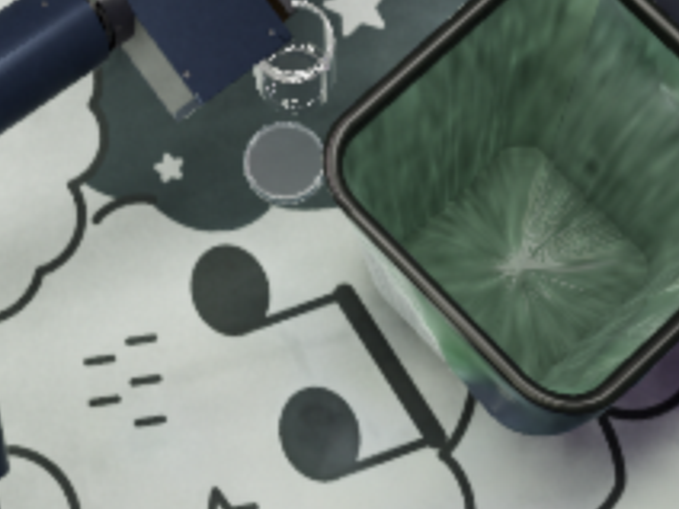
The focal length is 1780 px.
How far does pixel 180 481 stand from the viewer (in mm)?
1284

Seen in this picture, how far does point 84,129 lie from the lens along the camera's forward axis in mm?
1340

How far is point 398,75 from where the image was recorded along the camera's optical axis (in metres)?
1.055

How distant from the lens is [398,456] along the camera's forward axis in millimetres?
1289

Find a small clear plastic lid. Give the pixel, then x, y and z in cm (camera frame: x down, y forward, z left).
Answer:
(286, 168), at (-6.4, 132.0, 3.9)

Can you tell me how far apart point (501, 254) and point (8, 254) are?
1.201 ft

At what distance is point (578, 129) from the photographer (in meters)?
1.245

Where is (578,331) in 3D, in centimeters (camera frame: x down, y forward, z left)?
(5.6, 130.2, -17.4)

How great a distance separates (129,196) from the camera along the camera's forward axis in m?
1.329

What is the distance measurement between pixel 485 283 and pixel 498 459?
128 millimetres

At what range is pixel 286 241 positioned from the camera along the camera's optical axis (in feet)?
4.337

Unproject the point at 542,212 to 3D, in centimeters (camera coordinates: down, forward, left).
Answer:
(-3.1, 132.1, -15.0)

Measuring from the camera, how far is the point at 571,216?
4.331 ft

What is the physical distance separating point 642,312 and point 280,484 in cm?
31.4
